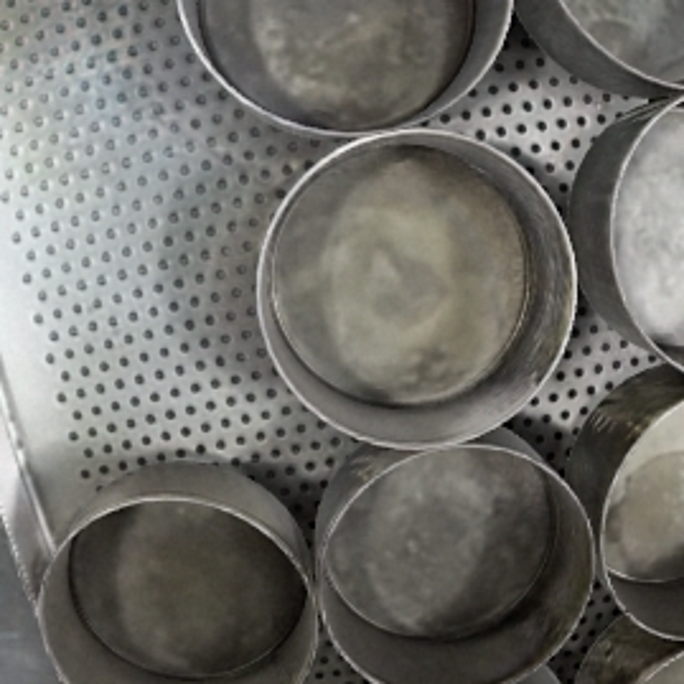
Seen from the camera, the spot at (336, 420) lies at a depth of 170 millimetres.
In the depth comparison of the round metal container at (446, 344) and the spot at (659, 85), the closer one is the spot at (659, 85).
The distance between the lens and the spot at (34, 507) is 194 millimetres.
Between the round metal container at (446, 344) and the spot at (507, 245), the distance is 27 millimetres.
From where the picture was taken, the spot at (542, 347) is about 178 millimetres away.
